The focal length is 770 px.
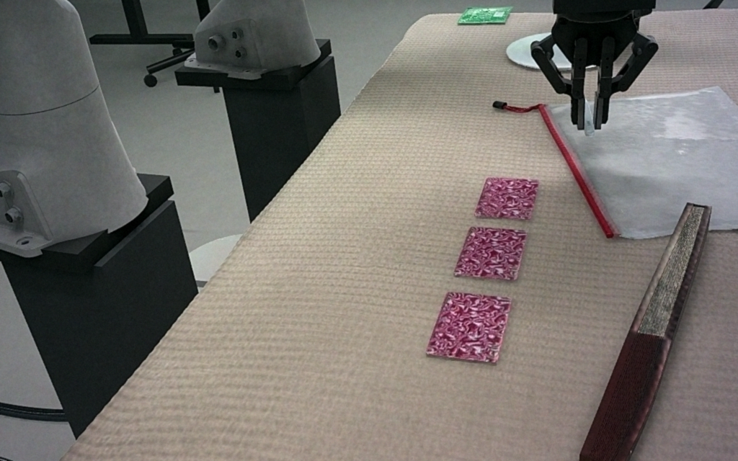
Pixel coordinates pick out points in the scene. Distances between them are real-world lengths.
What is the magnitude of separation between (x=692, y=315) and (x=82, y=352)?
25.63 inches

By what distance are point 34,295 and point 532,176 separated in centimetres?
57.3

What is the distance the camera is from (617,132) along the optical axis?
92.4 cm

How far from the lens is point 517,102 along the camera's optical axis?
3.418ft

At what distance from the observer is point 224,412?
588mm

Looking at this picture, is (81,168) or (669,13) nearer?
(81,168)

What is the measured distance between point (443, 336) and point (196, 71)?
75.4cm

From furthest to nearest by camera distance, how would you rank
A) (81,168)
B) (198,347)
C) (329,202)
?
(329,202) → (81,168) → (198,347)

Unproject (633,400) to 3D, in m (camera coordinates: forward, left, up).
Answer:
(0.542, -0.188, -0.120)

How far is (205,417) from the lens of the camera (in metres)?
0.586

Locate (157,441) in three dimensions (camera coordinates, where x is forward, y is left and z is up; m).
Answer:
(0.569, 0.157, -0.157)

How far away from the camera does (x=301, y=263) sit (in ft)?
2.479

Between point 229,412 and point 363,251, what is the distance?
236 millimetres

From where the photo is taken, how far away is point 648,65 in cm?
111.4

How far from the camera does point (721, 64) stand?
108.9cm

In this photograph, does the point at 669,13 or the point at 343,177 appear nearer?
the point at 343,177

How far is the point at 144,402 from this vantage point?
60.7 cm
